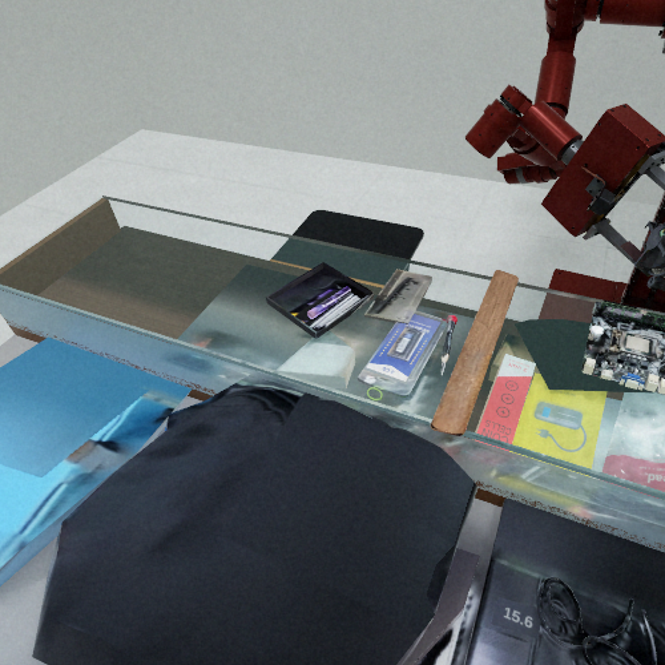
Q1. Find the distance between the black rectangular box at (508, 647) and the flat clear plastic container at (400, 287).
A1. 21.9 inches

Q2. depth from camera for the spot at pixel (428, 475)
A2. 27.2 inches

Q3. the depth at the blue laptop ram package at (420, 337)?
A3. 33.1 inches

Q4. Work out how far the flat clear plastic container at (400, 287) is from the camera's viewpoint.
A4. 36.5 inches

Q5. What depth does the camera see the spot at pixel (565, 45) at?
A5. 40.2 inches

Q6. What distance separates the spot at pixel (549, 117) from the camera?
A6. 28.2 inches

